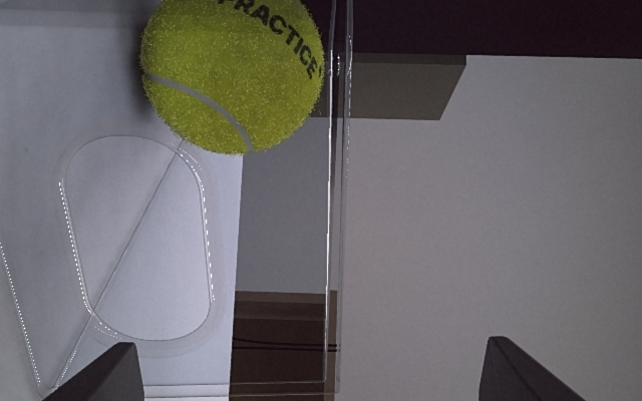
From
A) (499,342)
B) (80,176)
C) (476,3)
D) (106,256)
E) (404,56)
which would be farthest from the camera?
(404,56)

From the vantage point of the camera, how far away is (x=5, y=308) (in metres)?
0.146

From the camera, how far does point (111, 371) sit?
97mm

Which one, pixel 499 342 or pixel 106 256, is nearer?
pixel 499 342

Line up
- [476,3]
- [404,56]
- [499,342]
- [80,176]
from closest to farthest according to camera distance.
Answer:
[499,342], [80,176], [476,3], [404,56]

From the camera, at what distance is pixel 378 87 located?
6.691 feet

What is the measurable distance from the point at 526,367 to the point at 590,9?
1.784 m

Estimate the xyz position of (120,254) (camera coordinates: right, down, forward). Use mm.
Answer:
(-67, 18, 222)

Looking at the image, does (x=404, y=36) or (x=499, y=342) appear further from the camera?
(x=404, y=36)

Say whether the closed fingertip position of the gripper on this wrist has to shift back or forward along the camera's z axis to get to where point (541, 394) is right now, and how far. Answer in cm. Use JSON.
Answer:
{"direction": "back", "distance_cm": 2.7}

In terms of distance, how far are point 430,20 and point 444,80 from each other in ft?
0.953

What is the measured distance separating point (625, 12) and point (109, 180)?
1.753 metres

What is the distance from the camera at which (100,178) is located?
0.662 ft

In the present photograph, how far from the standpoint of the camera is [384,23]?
67.70 inches

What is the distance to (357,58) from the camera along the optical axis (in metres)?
1.862

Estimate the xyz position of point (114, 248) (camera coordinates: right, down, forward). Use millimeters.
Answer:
(-67, 16, 216)

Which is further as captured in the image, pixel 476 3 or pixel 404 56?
pixel 404 56

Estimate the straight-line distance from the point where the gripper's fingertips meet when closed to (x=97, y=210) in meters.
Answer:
0.113

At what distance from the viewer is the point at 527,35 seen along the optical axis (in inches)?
67.89

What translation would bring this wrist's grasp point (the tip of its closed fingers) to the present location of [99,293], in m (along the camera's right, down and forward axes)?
(-0.066, 0.000, 0.092)

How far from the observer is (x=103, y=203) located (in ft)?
0.672

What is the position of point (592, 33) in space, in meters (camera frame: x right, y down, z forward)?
(0.703, -0.433, 1.714)

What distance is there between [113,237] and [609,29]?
1757 millimetres

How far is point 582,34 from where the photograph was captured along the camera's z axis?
5.633ft

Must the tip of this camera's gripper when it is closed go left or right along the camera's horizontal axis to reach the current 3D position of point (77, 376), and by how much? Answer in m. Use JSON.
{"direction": "left", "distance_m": 0.033}

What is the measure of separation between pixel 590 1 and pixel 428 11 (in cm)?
40.2

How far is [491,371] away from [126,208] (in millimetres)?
156
